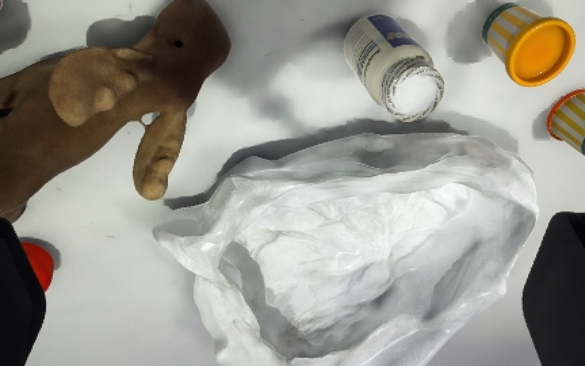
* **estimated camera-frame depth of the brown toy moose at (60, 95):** 30.0 cm.
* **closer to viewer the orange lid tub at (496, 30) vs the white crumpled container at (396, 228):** The orange lid tub.
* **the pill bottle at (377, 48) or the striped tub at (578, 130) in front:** The pill bottle.
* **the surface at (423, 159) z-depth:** 41.4 cm.
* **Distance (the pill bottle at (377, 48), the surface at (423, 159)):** 9.5 cm.
